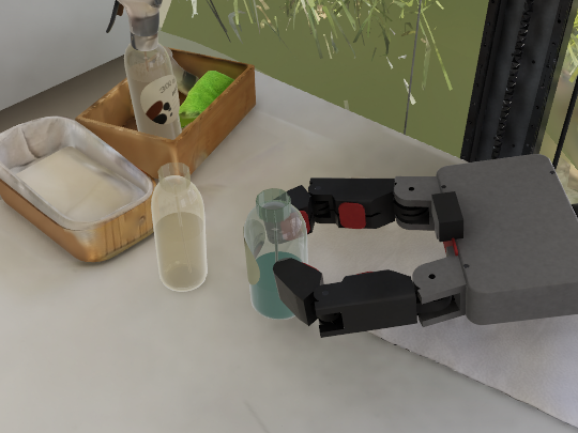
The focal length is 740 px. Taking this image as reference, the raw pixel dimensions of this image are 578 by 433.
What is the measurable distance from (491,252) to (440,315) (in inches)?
2.86

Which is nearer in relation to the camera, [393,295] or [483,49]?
[393,295]

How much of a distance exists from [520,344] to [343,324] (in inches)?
8.60

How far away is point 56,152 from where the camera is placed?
0.99 m

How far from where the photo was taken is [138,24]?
2.959ft

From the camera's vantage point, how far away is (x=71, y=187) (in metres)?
0.93

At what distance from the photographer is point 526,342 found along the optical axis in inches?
30.43

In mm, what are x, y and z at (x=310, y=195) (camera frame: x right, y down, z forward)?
(23, -22, 766)

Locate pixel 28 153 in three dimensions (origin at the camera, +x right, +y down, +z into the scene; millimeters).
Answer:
(-344, -83, 978)

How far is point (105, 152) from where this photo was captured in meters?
0.94

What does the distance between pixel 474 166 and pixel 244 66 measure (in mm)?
465

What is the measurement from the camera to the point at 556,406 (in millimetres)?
710

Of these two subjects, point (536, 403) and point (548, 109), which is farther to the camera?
point (548, 109)

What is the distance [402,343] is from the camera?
0.77 m

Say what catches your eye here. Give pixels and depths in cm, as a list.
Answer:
- clear container [179,273]: 80.9 cm
- basket [119,233]: 86.2 cm
- spray bottle [157,75]: 93.3 cm

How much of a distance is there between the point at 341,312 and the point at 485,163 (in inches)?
9.06

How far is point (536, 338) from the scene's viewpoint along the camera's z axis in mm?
777

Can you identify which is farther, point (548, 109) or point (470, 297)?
point (548, 109)
